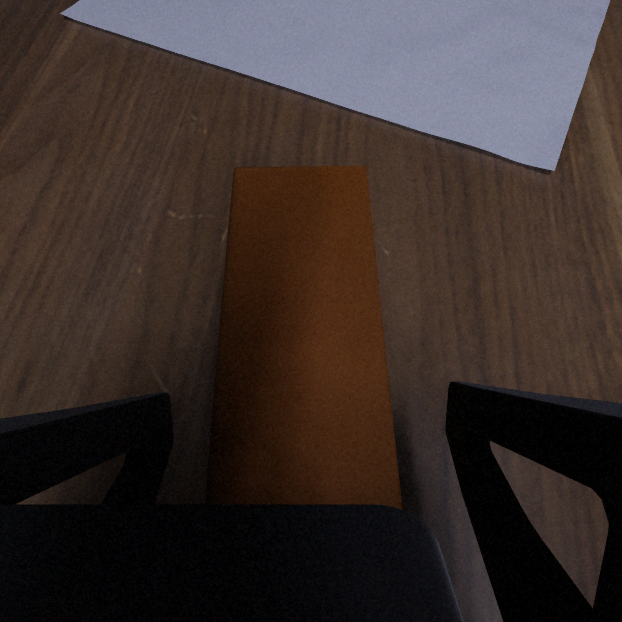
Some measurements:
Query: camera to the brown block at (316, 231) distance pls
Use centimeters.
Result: ~12.1 cm
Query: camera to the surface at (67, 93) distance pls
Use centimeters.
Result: ~23.2 cm
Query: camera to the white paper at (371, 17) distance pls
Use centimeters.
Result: ~25.7 cm
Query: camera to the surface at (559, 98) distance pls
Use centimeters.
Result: ~22.1 cm
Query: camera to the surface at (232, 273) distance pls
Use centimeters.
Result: ~11.5 cm
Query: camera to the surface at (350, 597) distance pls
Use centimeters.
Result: ~3.0 cm
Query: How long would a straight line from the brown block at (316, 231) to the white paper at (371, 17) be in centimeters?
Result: ~20.2 cm
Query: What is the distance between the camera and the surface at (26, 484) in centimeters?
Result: ~6.4 cm
